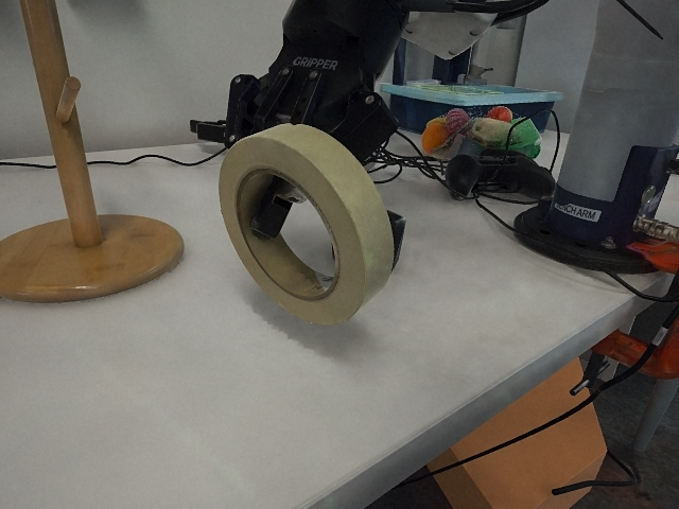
Relative to the camera, point (607, 32) is deeper than point (46, 459) by 18.4 centimetres.
Measured from the camera, point (86, 271) is 36.0 centimetres away.
The depth of point (331, 334) is 32.4 centimetres.
